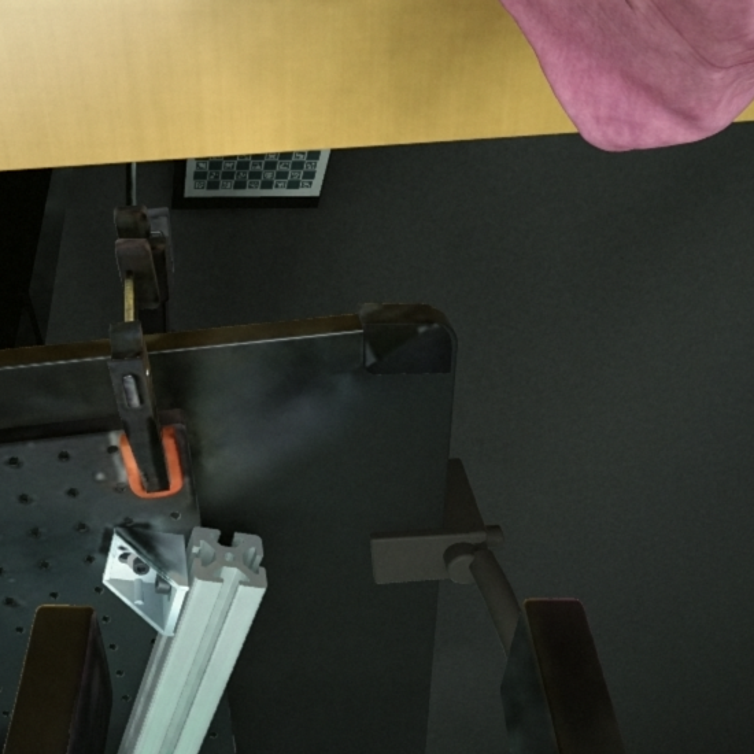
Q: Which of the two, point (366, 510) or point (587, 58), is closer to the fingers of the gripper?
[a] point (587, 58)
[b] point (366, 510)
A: a
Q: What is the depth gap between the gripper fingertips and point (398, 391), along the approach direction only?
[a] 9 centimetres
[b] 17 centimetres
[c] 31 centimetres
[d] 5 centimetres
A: c
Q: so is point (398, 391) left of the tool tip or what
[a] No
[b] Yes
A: a
